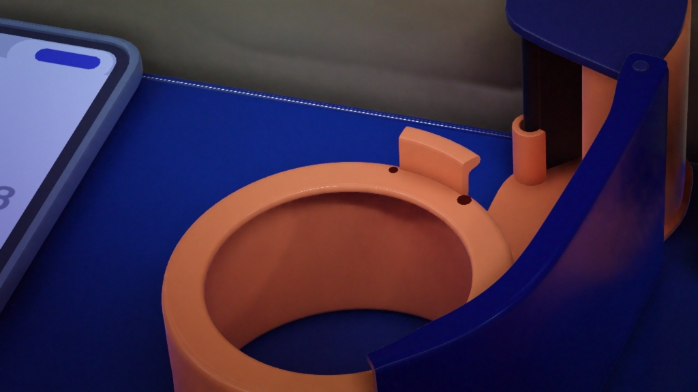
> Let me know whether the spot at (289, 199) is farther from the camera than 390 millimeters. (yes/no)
Yes.
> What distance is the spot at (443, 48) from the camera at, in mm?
573
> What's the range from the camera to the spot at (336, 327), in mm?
528
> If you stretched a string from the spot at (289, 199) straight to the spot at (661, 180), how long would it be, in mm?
87
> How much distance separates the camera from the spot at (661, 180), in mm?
512
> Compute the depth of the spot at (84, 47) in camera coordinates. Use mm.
596
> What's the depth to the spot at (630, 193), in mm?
487
